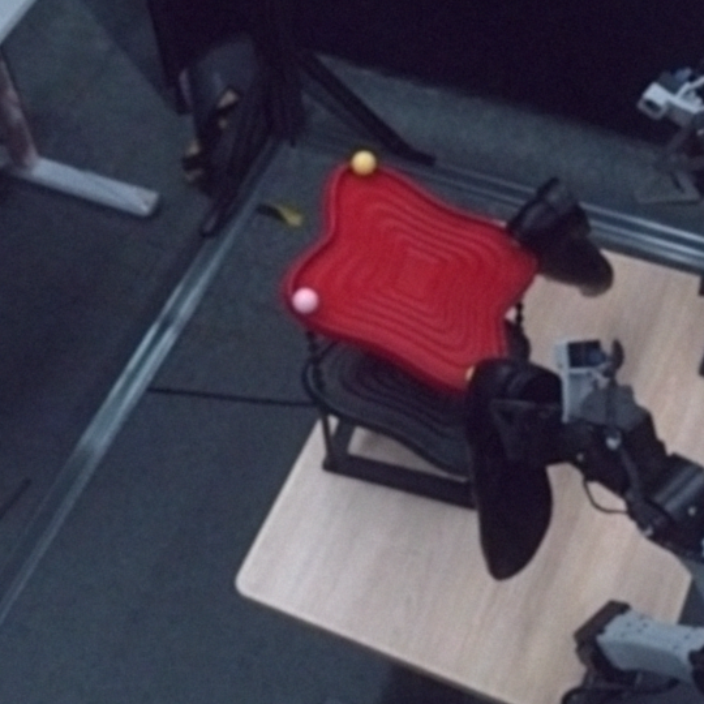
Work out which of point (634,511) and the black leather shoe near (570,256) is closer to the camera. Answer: Point (634,511) is closer.
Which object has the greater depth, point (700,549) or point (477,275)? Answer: It's point (477,275).
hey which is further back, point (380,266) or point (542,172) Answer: Point (542,172), I'd say.
